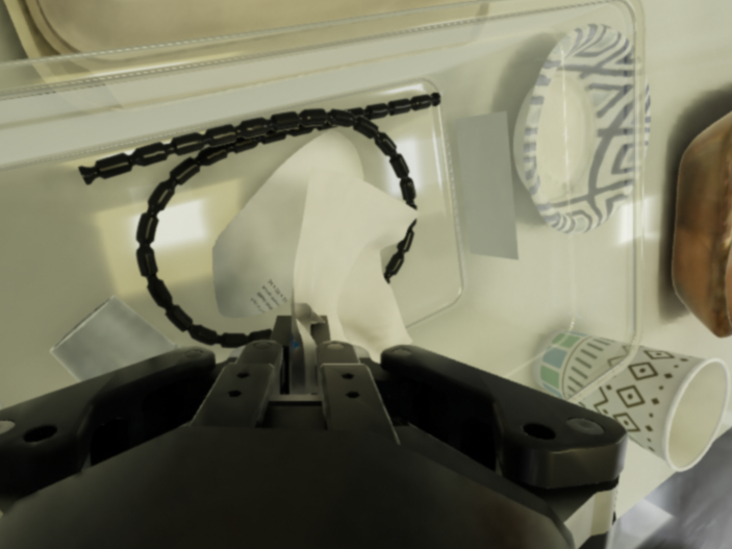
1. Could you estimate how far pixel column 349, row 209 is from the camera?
17.2 cm
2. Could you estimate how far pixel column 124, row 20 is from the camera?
13.7 cm
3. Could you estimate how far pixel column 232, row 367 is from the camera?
9.6 cm
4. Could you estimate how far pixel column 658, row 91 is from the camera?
44.9 cm
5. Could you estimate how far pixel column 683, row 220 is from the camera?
49.3 cm
